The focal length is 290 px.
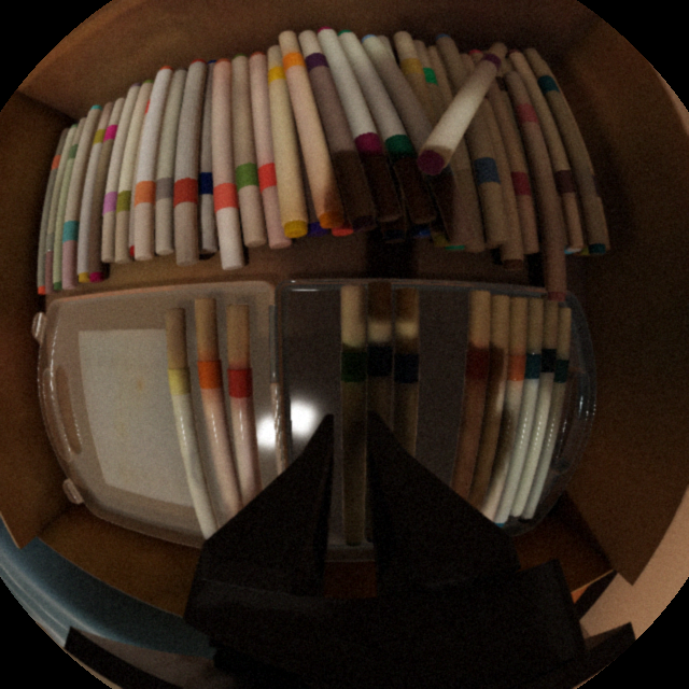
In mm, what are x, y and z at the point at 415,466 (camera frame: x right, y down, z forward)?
(18, 31, 67)

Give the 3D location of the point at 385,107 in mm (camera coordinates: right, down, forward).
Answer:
(17, -100, 91)

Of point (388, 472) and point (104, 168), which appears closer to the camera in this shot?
point (388, 472)

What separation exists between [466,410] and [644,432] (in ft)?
0.325

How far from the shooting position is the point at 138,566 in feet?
0.313

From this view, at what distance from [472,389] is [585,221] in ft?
0.311

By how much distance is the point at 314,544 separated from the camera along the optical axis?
0.081 m

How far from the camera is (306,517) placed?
0.168ft

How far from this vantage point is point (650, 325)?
7.7 cm

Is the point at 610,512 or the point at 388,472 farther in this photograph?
the point at 610,512

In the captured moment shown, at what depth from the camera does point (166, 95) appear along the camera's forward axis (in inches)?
3.64

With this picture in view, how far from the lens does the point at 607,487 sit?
9.7 cm

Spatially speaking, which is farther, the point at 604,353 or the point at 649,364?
the point at 604,353

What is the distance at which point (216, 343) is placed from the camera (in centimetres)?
11.2

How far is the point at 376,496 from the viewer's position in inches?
3.53

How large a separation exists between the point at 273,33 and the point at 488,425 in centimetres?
23.8

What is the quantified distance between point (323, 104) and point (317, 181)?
41mm
